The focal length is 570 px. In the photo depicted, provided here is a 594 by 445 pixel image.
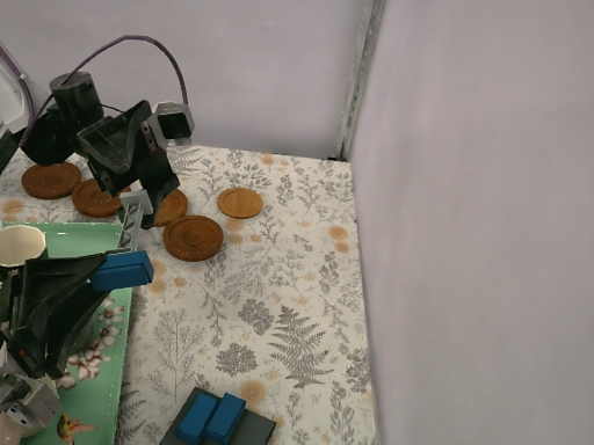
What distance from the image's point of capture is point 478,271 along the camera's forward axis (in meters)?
0.54

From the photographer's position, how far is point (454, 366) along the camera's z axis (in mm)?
575

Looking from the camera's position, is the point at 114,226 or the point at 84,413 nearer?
the point at 84,413

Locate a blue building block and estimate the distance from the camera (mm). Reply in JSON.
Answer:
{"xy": [129, 265], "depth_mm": 602}

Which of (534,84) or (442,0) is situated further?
(442,0)

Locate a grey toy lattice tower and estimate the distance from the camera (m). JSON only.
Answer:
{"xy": [128, 239], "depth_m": 0.650}

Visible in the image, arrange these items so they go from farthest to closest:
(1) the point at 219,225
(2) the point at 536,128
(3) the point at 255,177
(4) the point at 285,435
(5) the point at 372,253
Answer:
1. (3) the point at 255,177
2. (1) the point at 219,225
3. (5) the point at 372,253
4. (4) the point at 285,435
5. (2) the point at 536,128

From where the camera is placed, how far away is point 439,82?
0.71 metres

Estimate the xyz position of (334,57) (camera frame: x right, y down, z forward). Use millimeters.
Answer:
(79, -345, 1184)

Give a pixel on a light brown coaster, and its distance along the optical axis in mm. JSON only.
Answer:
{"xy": [241, 205], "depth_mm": 1120}

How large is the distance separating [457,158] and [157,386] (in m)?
0.52

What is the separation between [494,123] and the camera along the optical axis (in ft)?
1.75

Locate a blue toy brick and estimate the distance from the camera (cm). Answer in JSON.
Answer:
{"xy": [224, 415], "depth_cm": 75.9}

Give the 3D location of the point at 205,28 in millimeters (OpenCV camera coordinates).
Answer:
(-183, -391, 1142)

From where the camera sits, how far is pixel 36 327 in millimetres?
533

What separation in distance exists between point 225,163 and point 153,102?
218 mm

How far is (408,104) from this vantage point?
2.761 feet

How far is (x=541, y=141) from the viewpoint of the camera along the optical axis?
1.456 feet

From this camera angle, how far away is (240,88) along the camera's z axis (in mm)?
1233

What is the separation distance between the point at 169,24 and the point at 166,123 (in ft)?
1.45

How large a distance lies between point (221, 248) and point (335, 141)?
1.452 ft
